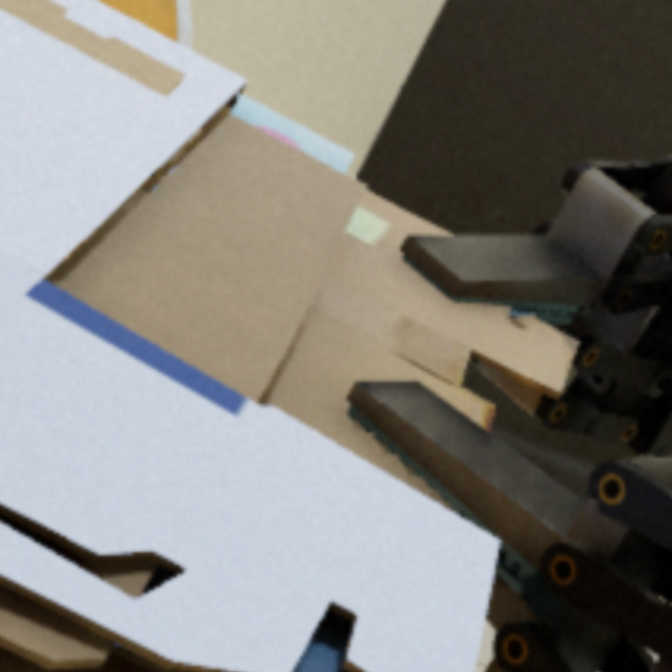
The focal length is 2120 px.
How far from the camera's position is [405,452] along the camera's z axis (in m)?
0.45

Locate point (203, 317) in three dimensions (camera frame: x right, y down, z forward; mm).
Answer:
(-27, -4, 438)

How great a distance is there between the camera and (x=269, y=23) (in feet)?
7.45

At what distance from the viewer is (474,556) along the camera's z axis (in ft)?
1.29

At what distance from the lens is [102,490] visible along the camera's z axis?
13.45 inches

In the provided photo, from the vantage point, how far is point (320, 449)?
0.40 m

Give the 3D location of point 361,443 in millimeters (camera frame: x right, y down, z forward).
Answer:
(5, 23, 454)

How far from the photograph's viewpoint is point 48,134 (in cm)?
47.5

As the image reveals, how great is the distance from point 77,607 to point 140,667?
0.03 meters

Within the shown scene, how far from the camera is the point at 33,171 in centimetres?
44.9

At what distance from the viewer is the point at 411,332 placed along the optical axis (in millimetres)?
529

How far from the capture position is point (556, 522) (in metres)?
0.43

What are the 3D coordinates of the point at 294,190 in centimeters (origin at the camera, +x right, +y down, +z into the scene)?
(-1.0, -3.7, 54.0)
